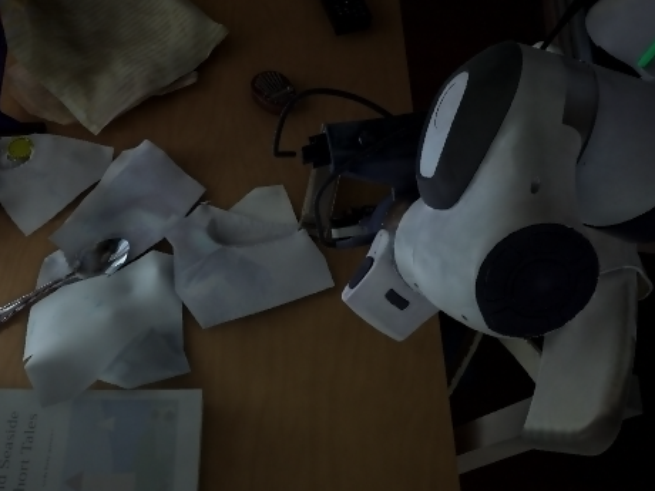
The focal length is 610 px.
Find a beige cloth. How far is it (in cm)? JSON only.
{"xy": [64, 33], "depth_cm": 80.6}
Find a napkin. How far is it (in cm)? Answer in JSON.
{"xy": [281, 261], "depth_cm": 68.5}
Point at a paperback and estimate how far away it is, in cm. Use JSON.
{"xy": [135, 454], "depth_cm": 57.0}
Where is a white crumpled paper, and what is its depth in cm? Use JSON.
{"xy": [140, 215], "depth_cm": 70.9}
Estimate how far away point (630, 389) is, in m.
0.48
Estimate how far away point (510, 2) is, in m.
2.03
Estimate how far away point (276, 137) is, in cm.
48.5
